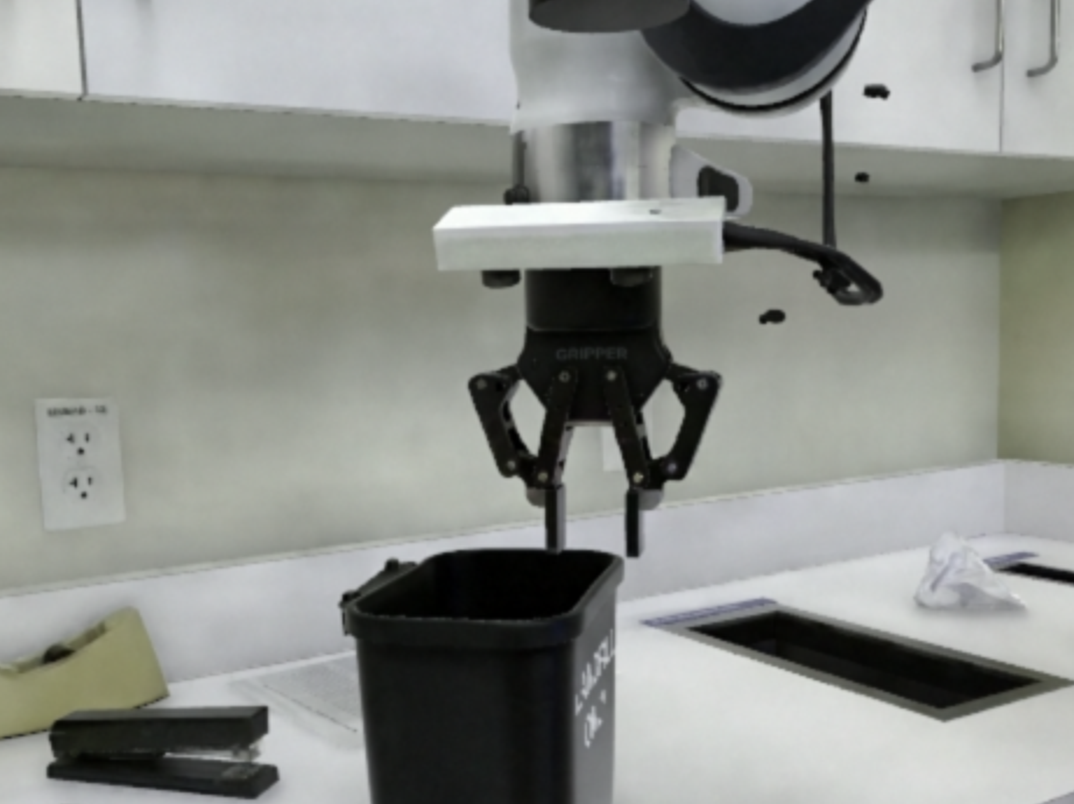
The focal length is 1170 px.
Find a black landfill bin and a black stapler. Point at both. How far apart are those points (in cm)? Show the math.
Black landfill bin: pixel (453, 695), depth ≈ 58.4 cm
Black stapler: pixel (75, 751), depth ≈ 83.2 cm
Gap across the image ≈ 28.7 cm
Depth gap = 83.2 - 58.4 = 24.8 cm
Total distance = √(gap across the image² + depth gap²) = √(28.7² + 24.8²) = 37.9 cm
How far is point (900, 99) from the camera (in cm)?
105.5
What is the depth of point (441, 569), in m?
0.751
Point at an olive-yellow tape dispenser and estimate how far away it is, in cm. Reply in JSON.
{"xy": [101, 665], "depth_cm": 97.1}
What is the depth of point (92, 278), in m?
1.030
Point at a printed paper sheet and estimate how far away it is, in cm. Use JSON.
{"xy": [329, 704], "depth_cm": 97.6}
